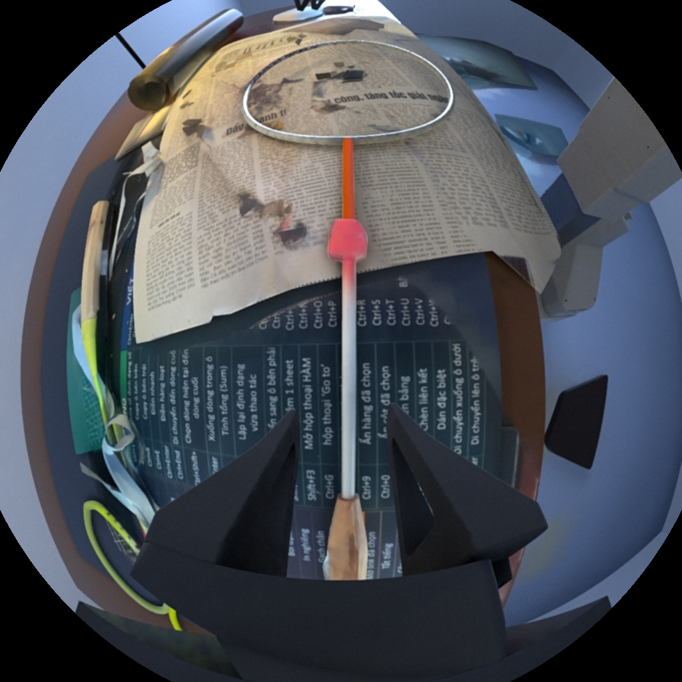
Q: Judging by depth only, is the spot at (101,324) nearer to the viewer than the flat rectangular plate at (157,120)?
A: yep
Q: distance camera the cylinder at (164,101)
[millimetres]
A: approximately 236 mm
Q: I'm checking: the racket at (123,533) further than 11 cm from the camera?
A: yep
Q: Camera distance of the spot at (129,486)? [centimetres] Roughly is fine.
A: approximately 15 cm
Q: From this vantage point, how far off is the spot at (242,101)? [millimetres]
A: approximately 174 mm
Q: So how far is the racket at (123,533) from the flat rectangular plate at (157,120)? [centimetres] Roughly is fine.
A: approximately 56 cm
